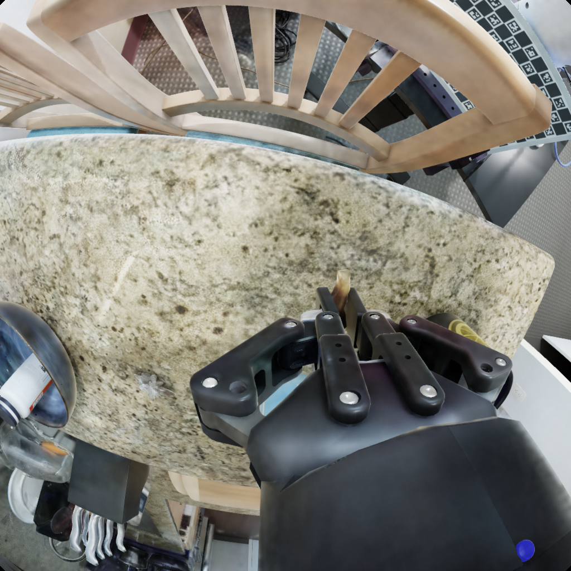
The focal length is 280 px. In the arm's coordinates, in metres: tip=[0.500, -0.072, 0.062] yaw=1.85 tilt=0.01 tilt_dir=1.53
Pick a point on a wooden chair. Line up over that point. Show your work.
Wooden chair: pixel (493, 80)
Going straight down, the gripper lands at: (320, 266)
Gap right in the image ≈ 0.127 m
Gap up in the image ≈ 0.171 m
Image right, in the arm's axes = (cos(yaw), sin(yaw)) = (cos(1.85), sin(1.85)) = (-0.276, 0.961)
Image up, in the arm's axes = (-sin(yaw), cos(yaw)) = (-0.961, -0.276)
Move = gap right × image right + gap up × image up = 0.127 × (-0.276, 0.961) + 0.171 × (-0.961, -0.276) = (-0.199, 0.075) m
Goal = tip + move = (0.500, -0.072) + (-0.199, 0.075) = (0.301, 0.003) m
Distance to move = √((-0.199)² + 0.075²) = 0.213 m
Lined up before the move (within 0.02 m)? 0.213 ≥ 0.02, so no
